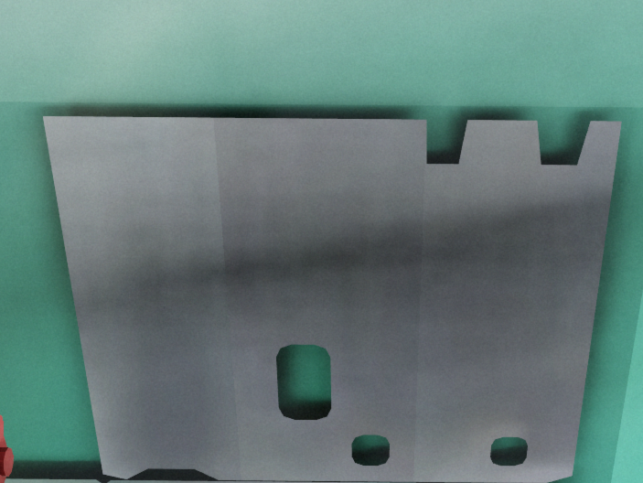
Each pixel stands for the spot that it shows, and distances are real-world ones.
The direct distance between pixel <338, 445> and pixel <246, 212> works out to 4.1 centimeters.
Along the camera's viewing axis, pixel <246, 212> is 13.7 centimeters out.
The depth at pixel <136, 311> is 14.6 centimeters.
